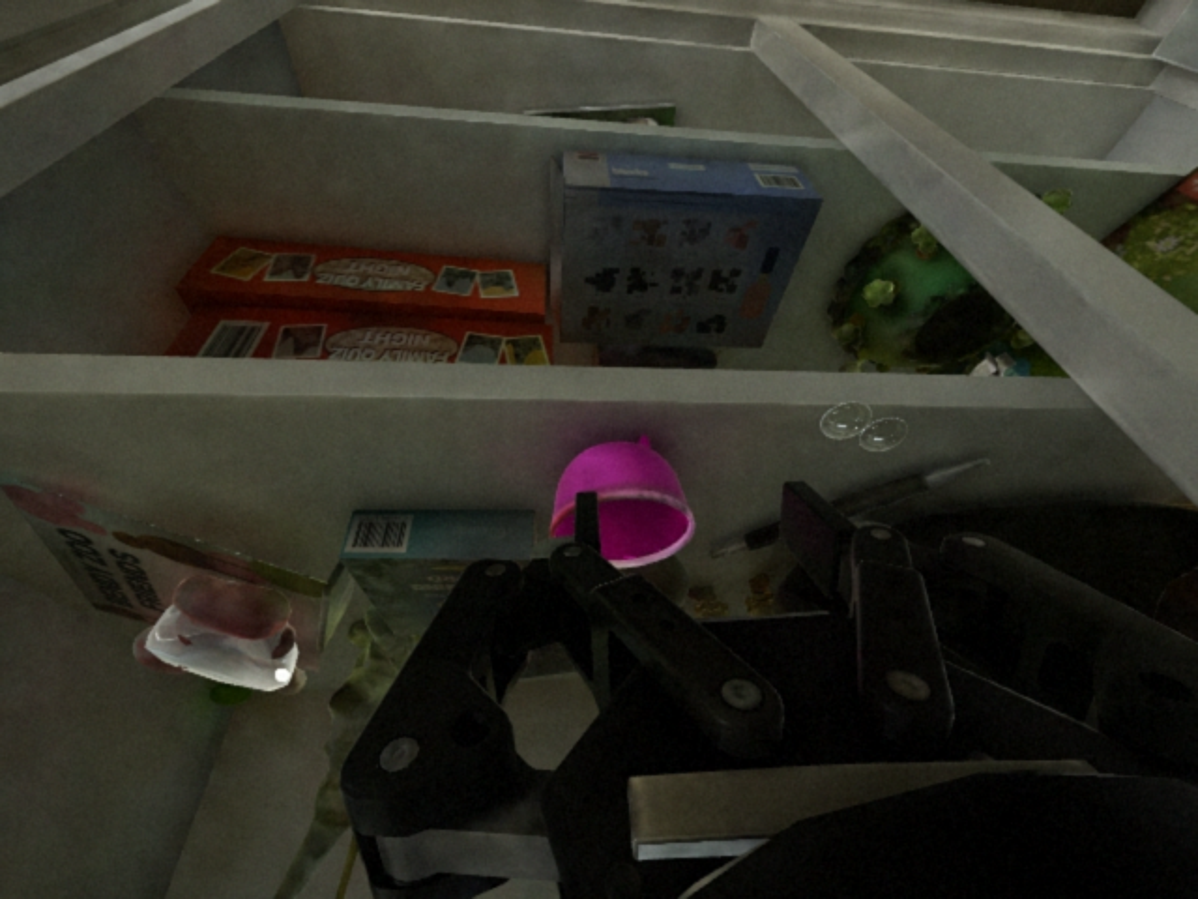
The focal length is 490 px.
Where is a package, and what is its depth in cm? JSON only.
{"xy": [145, 564], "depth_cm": 24.2}
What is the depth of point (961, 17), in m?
0.589
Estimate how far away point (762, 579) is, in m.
0.312
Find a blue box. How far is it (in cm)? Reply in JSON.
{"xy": [628, 270], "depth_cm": 39.2}
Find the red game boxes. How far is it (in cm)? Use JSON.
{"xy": [234, 272], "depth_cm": 38.3}
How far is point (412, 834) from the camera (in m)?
0.068
